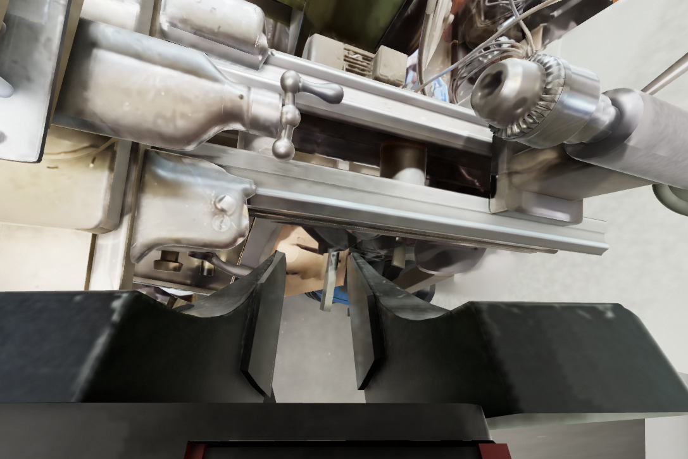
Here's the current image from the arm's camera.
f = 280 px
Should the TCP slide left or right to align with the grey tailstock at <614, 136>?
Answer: Right
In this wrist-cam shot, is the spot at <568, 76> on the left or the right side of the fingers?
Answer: Right
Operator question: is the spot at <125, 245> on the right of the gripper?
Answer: No
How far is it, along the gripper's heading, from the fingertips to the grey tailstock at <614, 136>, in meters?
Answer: 0.103 meters
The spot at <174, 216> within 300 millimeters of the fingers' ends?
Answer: Yes
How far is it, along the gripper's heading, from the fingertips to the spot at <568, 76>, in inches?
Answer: 3.9 inches
